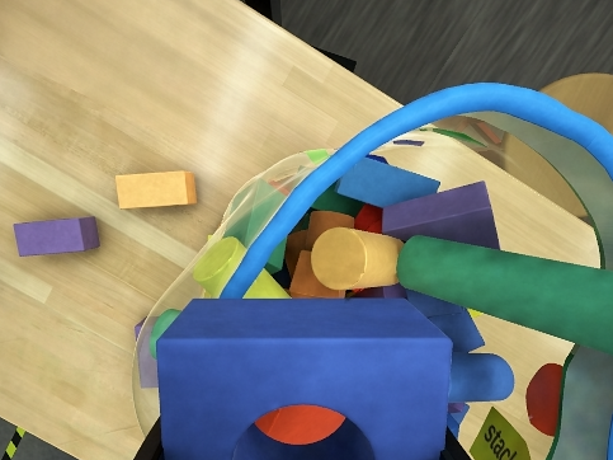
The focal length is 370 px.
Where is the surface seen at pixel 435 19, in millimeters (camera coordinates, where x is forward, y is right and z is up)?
(1401, 458, 750)

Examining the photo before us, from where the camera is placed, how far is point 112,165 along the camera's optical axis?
1.385 ft

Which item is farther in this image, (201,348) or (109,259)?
(109,259)

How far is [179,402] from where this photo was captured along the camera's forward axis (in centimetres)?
8.9

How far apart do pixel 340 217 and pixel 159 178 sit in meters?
0.212

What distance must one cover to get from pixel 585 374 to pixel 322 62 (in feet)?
1.203

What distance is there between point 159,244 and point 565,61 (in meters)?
1.613

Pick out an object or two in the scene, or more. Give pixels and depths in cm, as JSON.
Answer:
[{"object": "orange block", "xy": [182, 191], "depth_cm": 38.9}, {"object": "yellow-orange cylinder block", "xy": [361, 268], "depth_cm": 21.7}, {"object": "long green rod block", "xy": [490, 278], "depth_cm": 20.9}, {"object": "blue block", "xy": [315, 358], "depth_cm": 9.0}]

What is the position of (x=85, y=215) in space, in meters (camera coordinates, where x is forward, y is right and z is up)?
(0.426, -0.266, 0.017)

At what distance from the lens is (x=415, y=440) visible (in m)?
0.094

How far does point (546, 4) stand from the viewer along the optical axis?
4.628 ft

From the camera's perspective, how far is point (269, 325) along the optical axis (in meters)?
0.098

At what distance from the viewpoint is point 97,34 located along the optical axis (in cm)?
40.9

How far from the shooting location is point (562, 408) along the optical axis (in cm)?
22.0

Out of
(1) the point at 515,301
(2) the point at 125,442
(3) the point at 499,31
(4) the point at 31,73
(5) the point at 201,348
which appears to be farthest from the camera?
(3) the point at 499,31

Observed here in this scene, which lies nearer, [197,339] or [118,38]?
[197,339]

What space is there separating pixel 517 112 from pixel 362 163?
0.487 ft

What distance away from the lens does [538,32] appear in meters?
1.417
